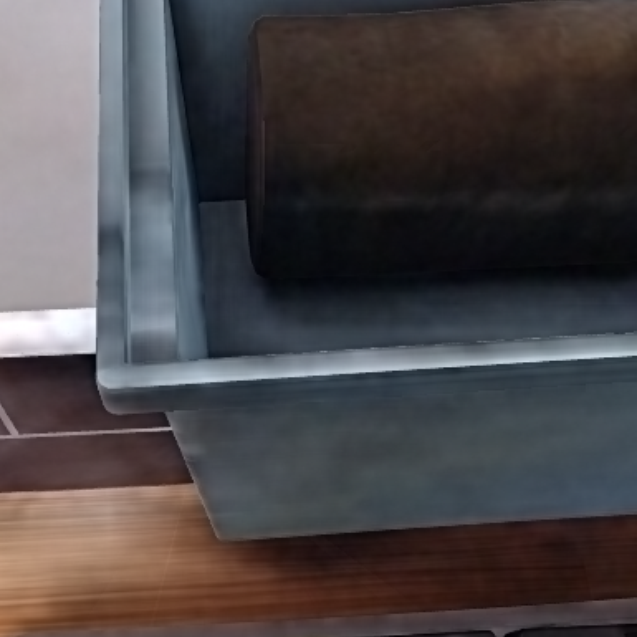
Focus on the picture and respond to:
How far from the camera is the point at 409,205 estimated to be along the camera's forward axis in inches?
6.16

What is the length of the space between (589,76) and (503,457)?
6.9 cm

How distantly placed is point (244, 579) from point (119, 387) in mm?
162

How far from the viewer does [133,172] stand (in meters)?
0.128

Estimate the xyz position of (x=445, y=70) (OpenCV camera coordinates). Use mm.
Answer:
(21, -42, 154)

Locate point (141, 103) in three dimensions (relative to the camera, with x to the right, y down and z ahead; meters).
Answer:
(-0.029, -0.034, 0.135)

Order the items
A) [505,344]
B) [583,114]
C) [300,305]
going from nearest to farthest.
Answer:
1. [505,344]
2. [583,114]
3. [300,305]

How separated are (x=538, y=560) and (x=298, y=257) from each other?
0.490 feet

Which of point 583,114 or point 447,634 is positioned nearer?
point 583,114

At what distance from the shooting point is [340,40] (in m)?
0.155

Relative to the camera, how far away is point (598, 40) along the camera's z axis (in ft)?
0.520

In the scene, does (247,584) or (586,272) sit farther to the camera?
(247,584)

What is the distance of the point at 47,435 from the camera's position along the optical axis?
8.49 inches

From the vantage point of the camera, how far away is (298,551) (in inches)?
10.04

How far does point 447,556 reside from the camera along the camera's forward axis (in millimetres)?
260

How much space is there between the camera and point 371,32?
0.158 m
